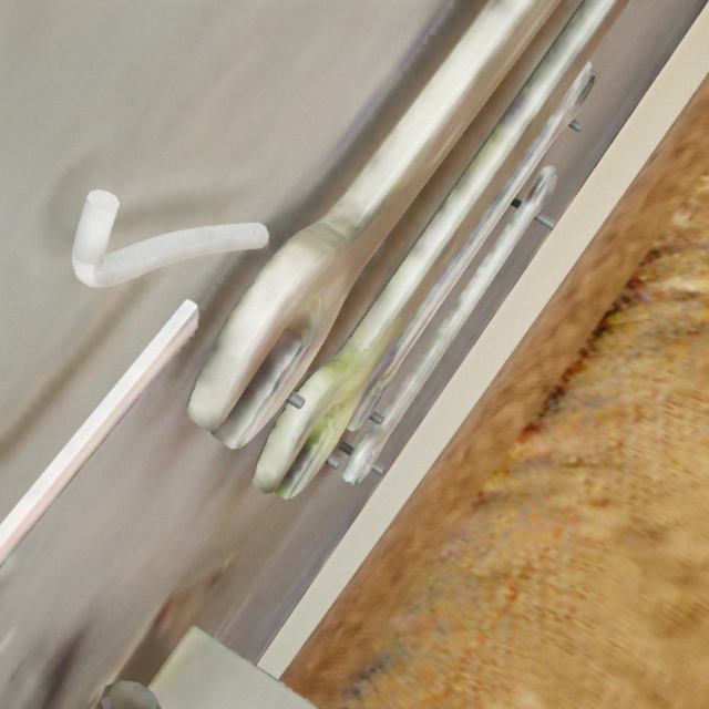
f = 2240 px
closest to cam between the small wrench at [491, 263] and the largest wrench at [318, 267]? the largest wrench
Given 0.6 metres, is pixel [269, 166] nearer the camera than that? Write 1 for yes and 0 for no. 1
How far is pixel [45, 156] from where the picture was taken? approx. 0.235 metres
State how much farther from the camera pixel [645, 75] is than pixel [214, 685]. approx. 0.164 metres
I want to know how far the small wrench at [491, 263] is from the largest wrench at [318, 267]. approx. 0.157 metres
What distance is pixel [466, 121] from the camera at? approx. 0.355 metres
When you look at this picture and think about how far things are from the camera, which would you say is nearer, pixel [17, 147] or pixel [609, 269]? pixel [17, 147]
